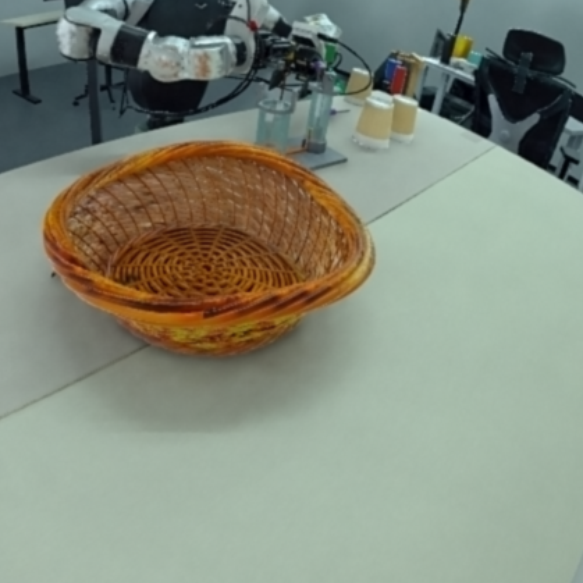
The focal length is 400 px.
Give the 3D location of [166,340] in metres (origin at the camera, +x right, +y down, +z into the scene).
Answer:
(-0.100, 0.041, 0.310)

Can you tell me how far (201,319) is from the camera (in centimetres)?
23.8

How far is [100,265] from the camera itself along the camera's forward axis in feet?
1.136

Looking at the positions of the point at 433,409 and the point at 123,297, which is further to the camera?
the point at 433,409

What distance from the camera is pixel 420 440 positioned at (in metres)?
0.294

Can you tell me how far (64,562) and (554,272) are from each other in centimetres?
64.1

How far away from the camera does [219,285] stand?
352 mm

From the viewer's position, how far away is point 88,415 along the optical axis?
0.843 ft

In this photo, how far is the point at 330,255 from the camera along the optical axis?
0.371 m

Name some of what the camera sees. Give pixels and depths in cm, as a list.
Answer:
- office chair (505, 102): 148.9 cm
- translucent cylindrical container (273, 117): 50.7 cm
- orange wicker basket (220, 272): 36.4 cm

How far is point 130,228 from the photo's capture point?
1.268 feet

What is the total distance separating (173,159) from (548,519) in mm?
508

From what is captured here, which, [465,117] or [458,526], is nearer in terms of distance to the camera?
[458,526]

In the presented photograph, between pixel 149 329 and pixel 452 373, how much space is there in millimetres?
268

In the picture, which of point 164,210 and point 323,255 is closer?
point 323,255

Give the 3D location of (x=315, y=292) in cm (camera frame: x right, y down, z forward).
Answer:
(1.6, 0.1, 26.8)

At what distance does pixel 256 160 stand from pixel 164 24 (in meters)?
0.414

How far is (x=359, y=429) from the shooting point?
0.294 meters
